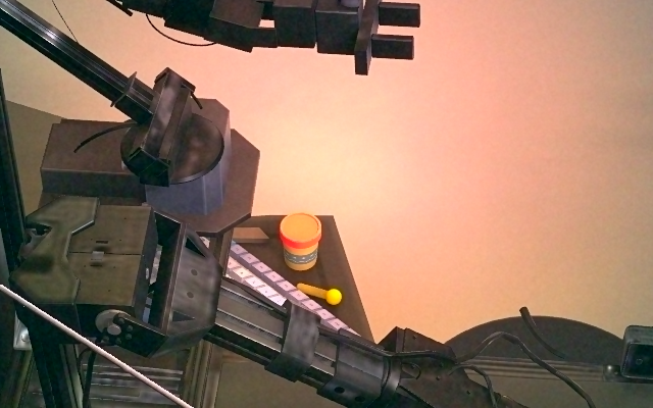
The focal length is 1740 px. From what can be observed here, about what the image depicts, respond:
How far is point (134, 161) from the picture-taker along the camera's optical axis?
1.661 metres

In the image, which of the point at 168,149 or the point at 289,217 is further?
the point at 289,217

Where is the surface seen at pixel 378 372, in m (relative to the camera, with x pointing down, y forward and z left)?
(0.117, 1.204, -0.036)

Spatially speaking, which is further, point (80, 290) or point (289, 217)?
point (289, 217)

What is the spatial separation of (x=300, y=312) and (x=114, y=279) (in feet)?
0.453

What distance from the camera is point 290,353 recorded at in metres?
1.174

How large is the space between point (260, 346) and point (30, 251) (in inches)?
6.52

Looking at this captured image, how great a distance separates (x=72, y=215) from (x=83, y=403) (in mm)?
170

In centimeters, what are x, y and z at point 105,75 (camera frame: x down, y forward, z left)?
(-12.2, 166.4, 21.1)

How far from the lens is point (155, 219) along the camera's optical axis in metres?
1.184

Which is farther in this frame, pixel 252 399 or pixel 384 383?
pixel 252 399

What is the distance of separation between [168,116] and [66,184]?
0.171m

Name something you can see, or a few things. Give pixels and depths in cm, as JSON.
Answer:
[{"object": "yellow ball-ended rod", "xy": [309, 290], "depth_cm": 188.8}, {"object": "small rectangular block", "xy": [252, 237], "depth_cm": 194.5}, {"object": "lidded container", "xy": [299, 235], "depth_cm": 188.9}]

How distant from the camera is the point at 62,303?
3.640 ft

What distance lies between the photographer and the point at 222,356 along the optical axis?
1.700m

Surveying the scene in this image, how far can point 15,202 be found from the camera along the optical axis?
1.570 m

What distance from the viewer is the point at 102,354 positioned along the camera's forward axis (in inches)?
20.11

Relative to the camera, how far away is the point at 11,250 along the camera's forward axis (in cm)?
161.9
